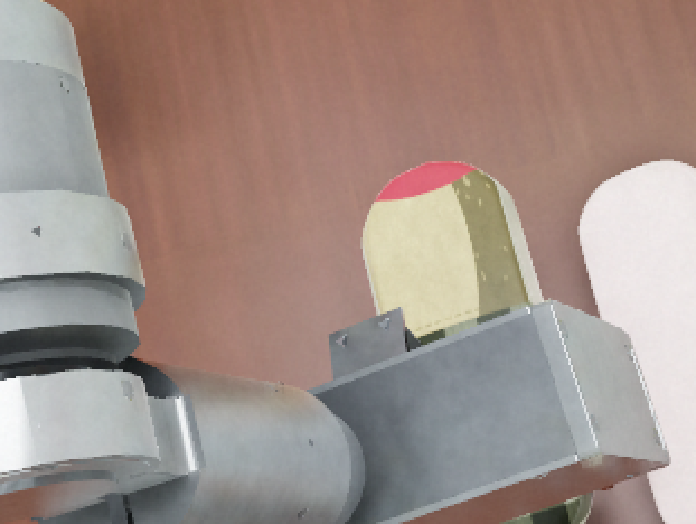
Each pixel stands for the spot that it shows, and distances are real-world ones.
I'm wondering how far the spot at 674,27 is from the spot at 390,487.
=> 36.1cm.
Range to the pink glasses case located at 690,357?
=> 68.1cm.
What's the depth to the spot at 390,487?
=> 48.0cm.
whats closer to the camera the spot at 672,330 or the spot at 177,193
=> The spot at 672,330.
